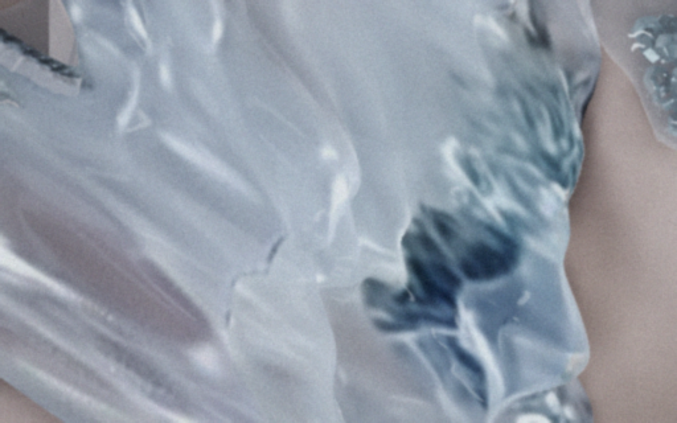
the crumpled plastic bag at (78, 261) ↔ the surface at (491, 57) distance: 214 mm
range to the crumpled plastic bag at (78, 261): 631 mm
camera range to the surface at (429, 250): 659 mm
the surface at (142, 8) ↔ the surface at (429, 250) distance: 169 mm
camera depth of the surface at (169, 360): 615 mm
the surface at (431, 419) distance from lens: 653 mm
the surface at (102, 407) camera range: 624 mm
